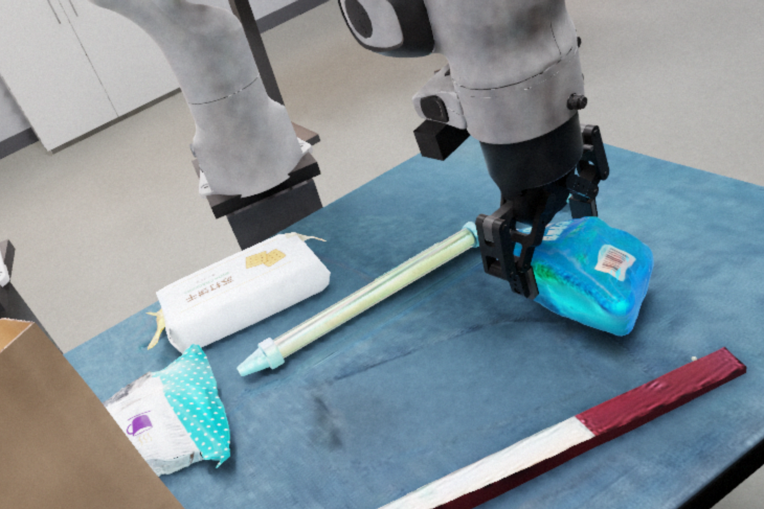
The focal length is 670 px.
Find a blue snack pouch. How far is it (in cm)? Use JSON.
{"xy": [614, 265], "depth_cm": 54.5}
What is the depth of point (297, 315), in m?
0.74
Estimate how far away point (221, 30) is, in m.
0.86
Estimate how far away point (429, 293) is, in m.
0.70
